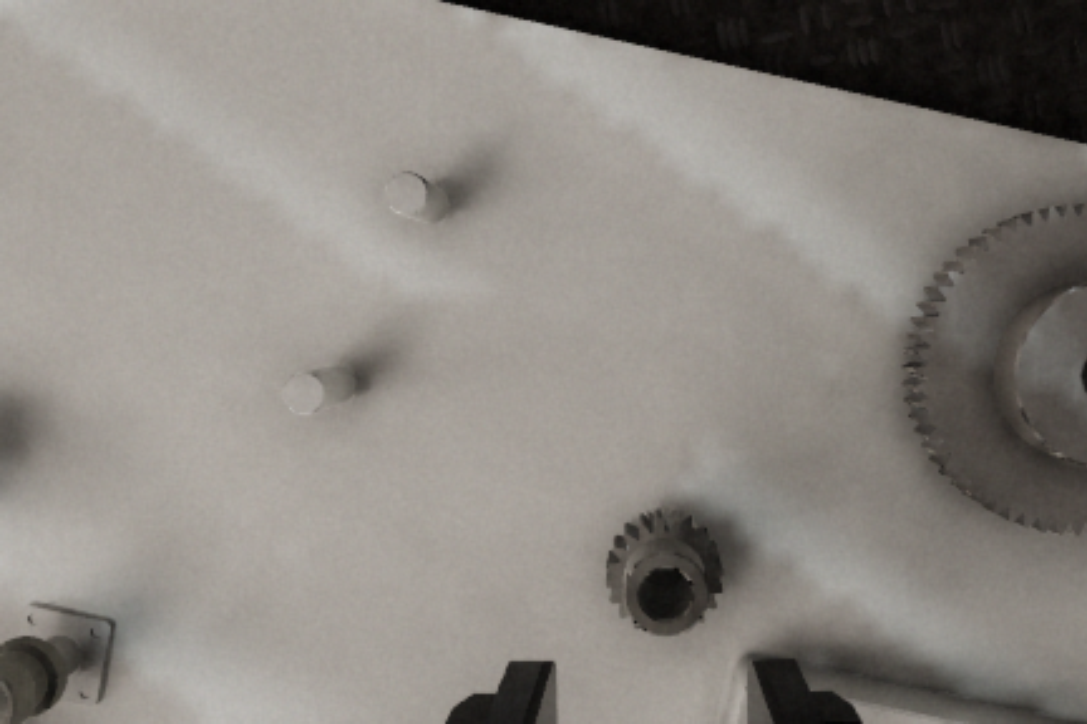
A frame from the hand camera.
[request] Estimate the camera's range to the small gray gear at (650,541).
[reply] 7.2 inches
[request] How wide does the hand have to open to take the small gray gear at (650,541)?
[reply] 0.9 inches
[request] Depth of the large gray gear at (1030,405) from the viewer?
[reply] 6.8 inches
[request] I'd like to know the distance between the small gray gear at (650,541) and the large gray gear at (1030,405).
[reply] 2.8 inches
